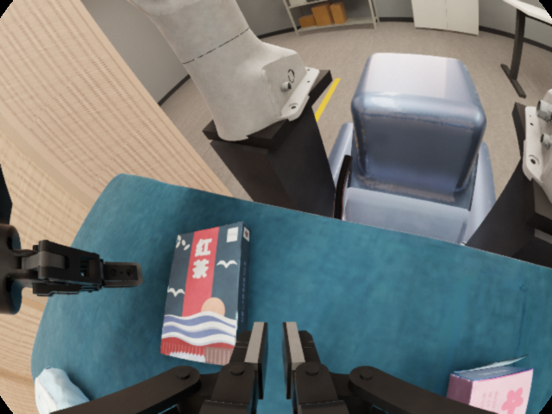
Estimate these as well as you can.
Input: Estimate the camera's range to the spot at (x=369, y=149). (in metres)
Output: It's about 0.337 m away.
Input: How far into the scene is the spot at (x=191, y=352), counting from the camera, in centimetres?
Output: Estimated at 18.0 cm.
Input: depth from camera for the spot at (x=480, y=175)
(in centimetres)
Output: 49.7 cm, roughly.
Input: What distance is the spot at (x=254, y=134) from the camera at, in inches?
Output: 12.7 in, roughly.
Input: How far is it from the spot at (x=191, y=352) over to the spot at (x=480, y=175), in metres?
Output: About 0.803 m.
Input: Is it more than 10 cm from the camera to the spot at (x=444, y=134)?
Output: yes
